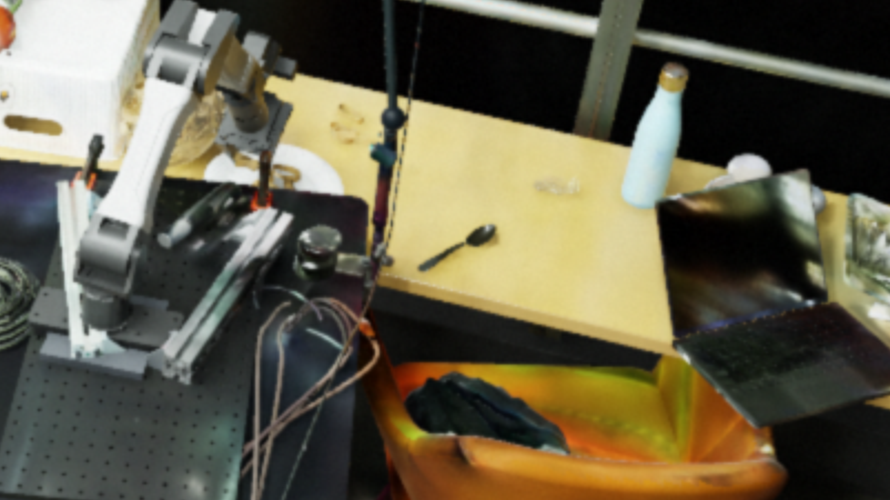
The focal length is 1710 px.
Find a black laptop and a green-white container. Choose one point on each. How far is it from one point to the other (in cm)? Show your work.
Black laptop: at (824, 356), depth ≈ 253.6 cm
Green-white container: at (888, 272), depth ≈ 266.1 cm
Difference in the image plane ≈ 18.4 cm
Depth difference = 266.1 − 253.6 = 12.5 cm
Straight-line distance = √(difference in the image plane² + depth difference²) = √(18.4² + 12.5²) = 22.2 cm
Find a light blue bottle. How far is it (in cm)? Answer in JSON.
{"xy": [644, 172], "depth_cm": 274.8}
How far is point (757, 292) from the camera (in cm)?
260.3
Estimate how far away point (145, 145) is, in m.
2.22
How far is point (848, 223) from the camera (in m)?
2.72
